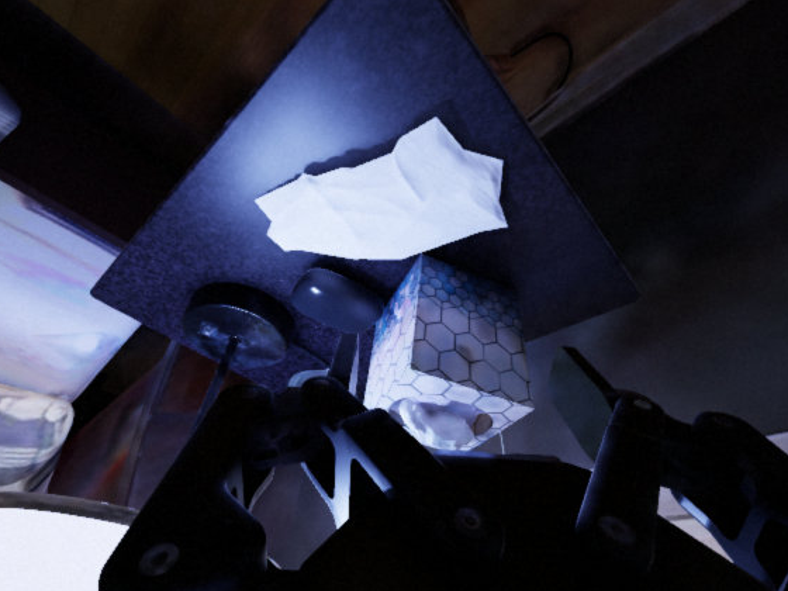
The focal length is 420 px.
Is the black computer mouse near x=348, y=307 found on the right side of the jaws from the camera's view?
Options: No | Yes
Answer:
No
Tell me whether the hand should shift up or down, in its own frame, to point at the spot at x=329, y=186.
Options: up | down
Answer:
up
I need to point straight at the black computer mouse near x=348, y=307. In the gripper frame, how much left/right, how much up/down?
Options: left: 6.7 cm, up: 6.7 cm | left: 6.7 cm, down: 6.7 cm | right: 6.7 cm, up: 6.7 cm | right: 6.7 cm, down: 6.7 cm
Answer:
left: 6.7 cm, down: 6.7 cm
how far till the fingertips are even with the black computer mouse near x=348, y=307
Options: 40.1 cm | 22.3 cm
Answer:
22.3 cm
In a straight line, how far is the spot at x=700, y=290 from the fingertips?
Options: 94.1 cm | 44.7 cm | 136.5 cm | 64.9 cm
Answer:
44.7 cm
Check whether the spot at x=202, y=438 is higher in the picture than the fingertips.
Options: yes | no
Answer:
no
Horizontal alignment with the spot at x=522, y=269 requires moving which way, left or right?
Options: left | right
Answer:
right
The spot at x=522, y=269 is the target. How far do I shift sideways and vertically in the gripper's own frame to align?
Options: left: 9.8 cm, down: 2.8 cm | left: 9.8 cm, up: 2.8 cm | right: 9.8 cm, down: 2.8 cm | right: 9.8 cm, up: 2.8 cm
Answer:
right: 9.8 cm, down: 2.8 cm
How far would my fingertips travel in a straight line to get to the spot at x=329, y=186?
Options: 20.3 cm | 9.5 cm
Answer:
20.3 cm
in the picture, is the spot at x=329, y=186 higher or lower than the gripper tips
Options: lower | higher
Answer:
higher
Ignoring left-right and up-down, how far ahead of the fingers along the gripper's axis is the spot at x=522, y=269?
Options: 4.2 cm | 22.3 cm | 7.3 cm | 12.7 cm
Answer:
22.3 cm
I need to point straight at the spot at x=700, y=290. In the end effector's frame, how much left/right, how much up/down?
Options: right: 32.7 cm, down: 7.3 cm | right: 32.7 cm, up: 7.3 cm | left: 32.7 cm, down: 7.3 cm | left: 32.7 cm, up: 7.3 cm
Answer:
right: 32.7 cm, down: 7.3 cm
